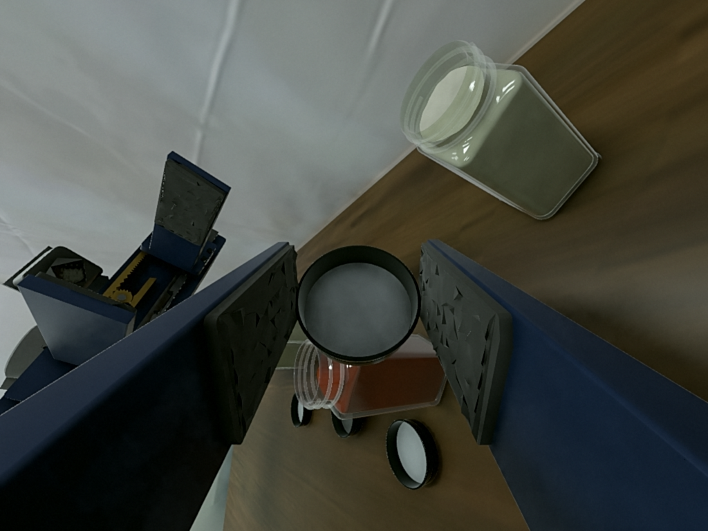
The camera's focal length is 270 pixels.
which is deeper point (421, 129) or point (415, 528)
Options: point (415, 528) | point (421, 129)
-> point (415, 528)
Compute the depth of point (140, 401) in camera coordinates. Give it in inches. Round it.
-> 1 in
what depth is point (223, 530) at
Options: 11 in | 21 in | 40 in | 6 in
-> 21 in
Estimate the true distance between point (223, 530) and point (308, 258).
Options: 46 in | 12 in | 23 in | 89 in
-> 23 in
